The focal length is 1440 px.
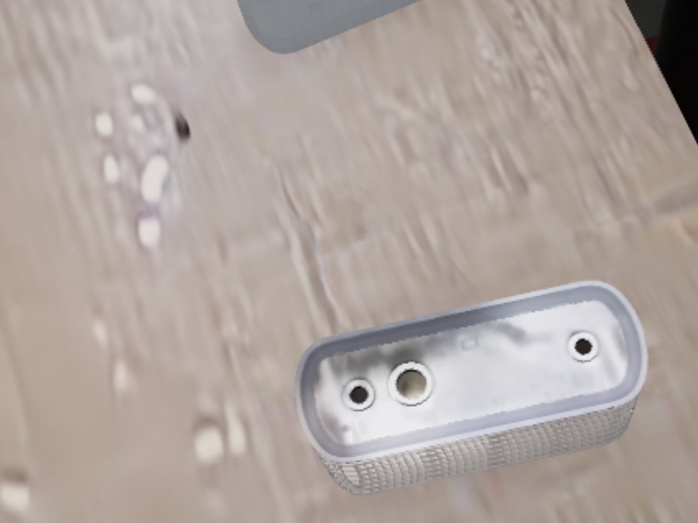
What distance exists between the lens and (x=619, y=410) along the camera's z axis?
40.3cm

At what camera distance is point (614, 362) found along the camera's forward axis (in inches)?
15.80

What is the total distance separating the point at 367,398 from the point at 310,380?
1.7 cm

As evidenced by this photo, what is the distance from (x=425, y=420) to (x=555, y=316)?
0.05 m

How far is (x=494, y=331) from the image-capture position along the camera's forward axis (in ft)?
1.34

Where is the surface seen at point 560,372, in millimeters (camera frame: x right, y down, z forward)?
(59, 31, 402)

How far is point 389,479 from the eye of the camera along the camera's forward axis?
1.407ft

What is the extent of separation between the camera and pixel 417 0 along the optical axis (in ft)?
1.64

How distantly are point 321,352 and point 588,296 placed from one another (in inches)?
3.03

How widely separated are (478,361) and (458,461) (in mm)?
36

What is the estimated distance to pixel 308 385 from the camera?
40.8 centimetres

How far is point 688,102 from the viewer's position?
58.3 centimetres

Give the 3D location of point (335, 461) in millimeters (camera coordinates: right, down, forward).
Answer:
(-4, 56, 399)

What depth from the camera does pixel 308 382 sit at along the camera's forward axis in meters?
0.41

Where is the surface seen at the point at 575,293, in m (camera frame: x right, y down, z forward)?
(0.064, 0.009, 0.409)

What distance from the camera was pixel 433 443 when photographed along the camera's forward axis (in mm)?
398

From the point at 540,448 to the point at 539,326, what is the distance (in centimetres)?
4.3
